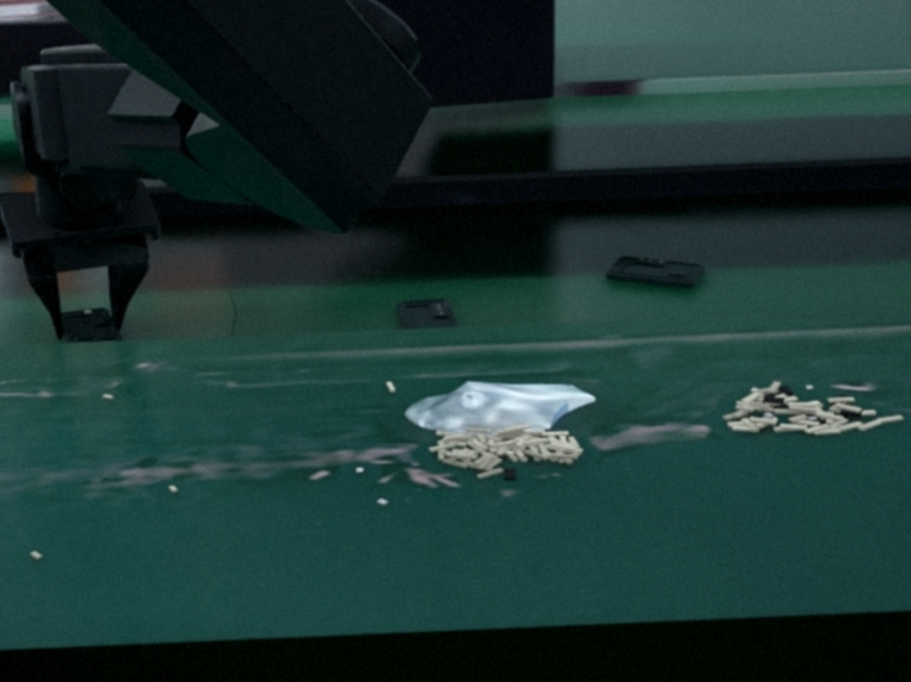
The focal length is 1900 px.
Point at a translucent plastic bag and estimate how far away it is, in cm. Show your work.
Location: (488, 407)
Opposite edges: (409, 406), (567, 411)
Span in the image = √((567 − 409)² + (411 − 406)²) = 158 px
True span ≈ 10.0 cm
Depth = focal length × true span / span in the image = 1900 × 10.0 / 158 = 120.3 cm
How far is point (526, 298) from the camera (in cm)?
141.6
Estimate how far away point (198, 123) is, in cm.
98.3
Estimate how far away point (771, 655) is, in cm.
97.3
